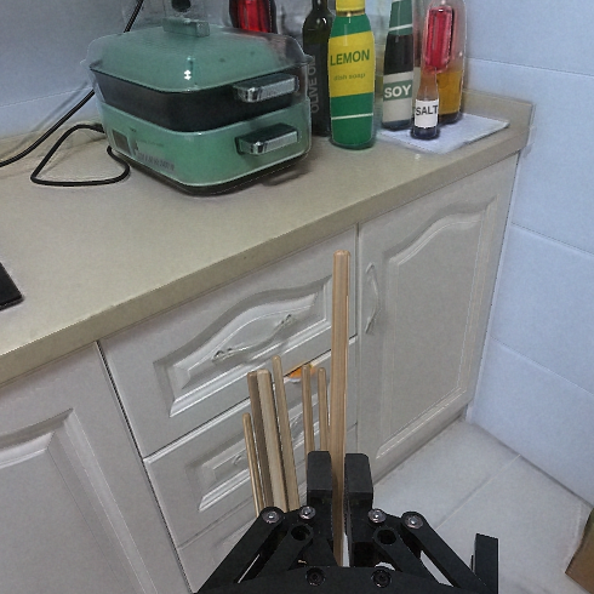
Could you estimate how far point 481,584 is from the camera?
5.09 inches

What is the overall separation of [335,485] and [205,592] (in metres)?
0.061

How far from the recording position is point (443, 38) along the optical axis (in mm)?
909

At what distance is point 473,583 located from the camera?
0.130 meters

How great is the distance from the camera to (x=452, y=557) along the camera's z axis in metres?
0.137

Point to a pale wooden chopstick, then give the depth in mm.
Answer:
(264, 381), 268 mm

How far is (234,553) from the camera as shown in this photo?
0.137 metres

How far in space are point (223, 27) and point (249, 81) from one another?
0.243 meters

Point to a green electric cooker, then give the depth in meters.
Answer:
(253,90), 0.701 meters

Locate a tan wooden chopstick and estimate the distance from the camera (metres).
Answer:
[250, 449], 0.271 metres

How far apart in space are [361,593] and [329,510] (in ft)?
0.108

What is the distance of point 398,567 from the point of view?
5.27 inches

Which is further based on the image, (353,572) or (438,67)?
(438,67)

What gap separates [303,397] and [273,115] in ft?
2.034

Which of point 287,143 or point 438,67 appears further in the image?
point 438,67

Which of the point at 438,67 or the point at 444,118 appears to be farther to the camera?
the point at 444,118

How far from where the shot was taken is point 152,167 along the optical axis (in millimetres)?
867

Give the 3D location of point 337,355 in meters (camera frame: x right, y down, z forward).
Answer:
(0.013, 0.019, 0.172)

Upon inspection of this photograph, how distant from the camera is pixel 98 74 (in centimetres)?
86.8

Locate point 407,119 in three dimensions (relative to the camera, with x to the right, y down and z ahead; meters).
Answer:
(0.215, -0.344, 1.016)
